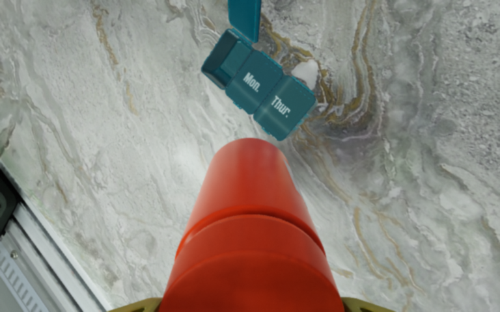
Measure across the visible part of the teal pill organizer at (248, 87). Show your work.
Physical span ≈ 4.1 cm
Edge pixels: (238, 107), (275, 62)
Span in the image = √((275 − 238)² + (107 − 62)²) = 58 px
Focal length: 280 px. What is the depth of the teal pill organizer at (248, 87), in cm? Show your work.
Depth = focal length × physical span / span in the image = 280 × 4.1 / 58 = 19.8 cm
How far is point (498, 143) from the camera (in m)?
0.17
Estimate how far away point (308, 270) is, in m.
0.07
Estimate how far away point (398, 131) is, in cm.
19.0
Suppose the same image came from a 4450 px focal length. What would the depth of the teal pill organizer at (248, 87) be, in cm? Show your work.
Depth = focal length × physical span / span in the image = 4450 × 4.1 / 58 = 314.6 cm
